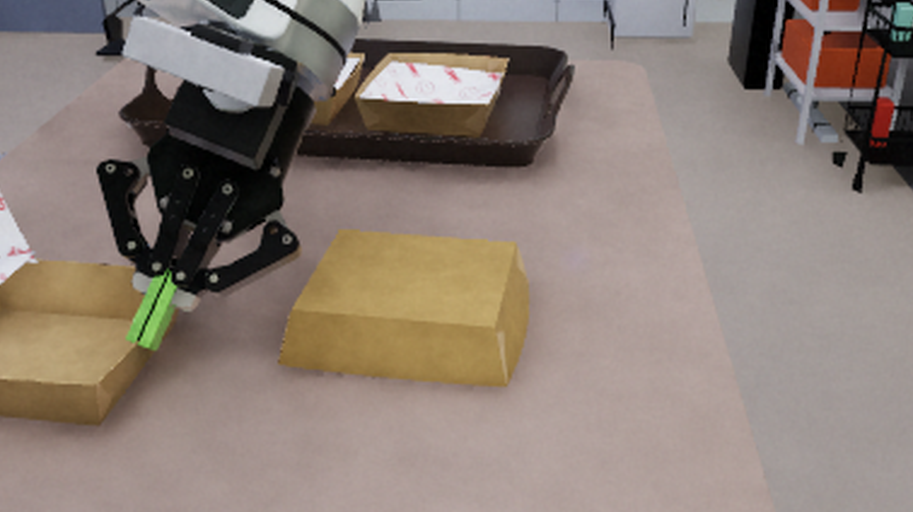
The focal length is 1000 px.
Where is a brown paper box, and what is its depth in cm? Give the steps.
Pixel: (402, 291)
Edges: (297, 298), (528, 316)
Size in the image = sqrt((528 - 297)**2 + (316 - 298)**2) = 232 px
Physical size ~ 14.8 cm
Depth = focal length * physical size / size in the image = 1000 * 14.8 / 232 = 63.8 cm
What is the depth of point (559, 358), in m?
0.612
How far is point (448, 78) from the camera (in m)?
1.021
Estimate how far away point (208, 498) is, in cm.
50.4
